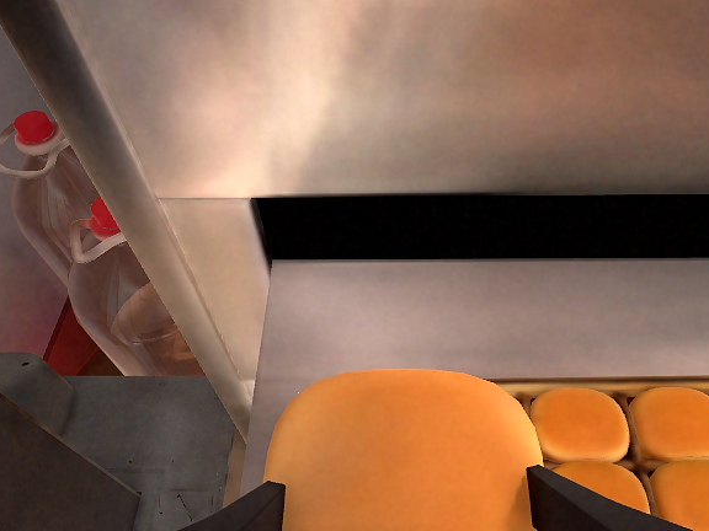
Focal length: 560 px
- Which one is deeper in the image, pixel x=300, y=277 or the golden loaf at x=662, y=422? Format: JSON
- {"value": "pixel x=300, y=277"}
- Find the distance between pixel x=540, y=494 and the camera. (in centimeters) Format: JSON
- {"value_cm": 9.5}
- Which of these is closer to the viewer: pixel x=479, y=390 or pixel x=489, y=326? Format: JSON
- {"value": "pixel x=479, y=390"}
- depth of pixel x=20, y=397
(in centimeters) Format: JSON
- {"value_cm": 83.5}
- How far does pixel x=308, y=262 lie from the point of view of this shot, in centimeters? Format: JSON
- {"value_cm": 44.2}
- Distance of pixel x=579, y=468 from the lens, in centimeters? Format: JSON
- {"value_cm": 32.7}
